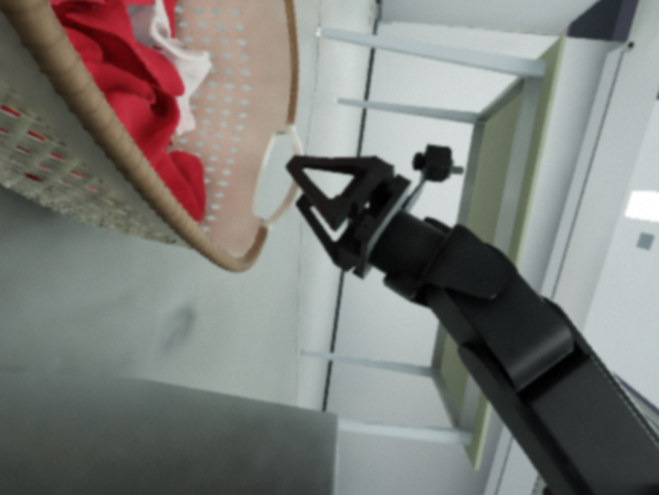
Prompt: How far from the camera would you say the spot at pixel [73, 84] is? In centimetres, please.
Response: 10.3

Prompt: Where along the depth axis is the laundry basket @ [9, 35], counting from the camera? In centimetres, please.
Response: 10.5

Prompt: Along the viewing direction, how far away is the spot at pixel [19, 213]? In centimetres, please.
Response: 25.4

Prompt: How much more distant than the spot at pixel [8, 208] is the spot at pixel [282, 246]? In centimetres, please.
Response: 88.0

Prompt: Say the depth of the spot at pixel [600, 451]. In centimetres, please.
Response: 24.4

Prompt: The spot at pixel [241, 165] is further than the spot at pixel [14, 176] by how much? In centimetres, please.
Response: 15.6

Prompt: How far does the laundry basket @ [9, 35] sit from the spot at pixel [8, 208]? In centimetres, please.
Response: 19.3

